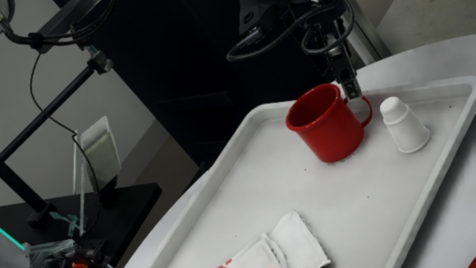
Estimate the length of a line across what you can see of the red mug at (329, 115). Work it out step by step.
True size ≈ 11.2 cm
Opposite edges: (306, 92), (359, 145)
Size in the image = √((359 − 306)² + (145 − 92)²) = 75 px
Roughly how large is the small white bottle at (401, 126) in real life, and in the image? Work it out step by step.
True size ≈ 7.9 cm
Opposite edges: (381, 102), (421, 149)
Size in the image = √((421 − 381)² + (149 − 102)²) = 62 px
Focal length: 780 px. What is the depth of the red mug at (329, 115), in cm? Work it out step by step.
Distance = focal length × true size / size in the image = 780 × 11.2 / 75 = 116.5 cm
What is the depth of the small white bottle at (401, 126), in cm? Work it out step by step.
Distance = focal length × true size / size in the image = 780 × 7.9 / 62 = 99.4 cm
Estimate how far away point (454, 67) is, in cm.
111.8
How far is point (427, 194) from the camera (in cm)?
90.9
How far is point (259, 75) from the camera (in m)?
2.363
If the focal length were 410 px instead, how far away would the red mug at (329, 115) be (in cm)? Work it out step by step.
Distance = focal length × true size / size in the image = 410 × 11.2 / 75 = 61.2 cm
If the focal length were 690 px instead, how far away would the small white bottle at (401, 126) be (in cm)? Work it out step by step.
Distance = focal length × true size / size in the image = 690 × 7.9 / 62 = 87.9 cm
